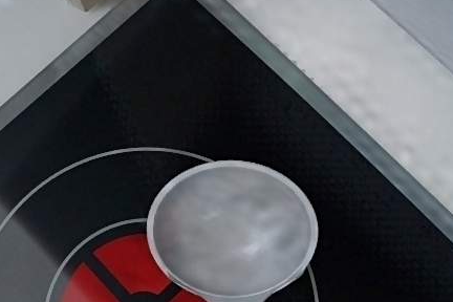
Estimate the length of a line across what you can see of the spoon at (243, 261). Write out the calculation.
Physical size ≈ 3.4 cm
Opposite edges: (187, 291), (317, 223)
Size in the image = √((317 - 187)² + (291 - 223)²) = 147 px
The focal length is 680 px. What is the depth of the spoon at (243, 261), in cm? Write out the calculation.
Distance from the camera = focal length · physical size / size in the image = 680 · 3.4 / 147 = 15.7 cm
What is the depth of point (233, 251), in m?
0.165
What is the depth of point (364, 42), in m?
0.230
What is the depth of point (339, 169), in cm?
21.6
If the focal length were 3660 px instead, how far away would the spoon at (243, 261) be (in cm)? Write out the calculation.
Distance from the camera = focal length · physical size / size in the image = 3660 · 3.4 / 147 = 84.7 cm
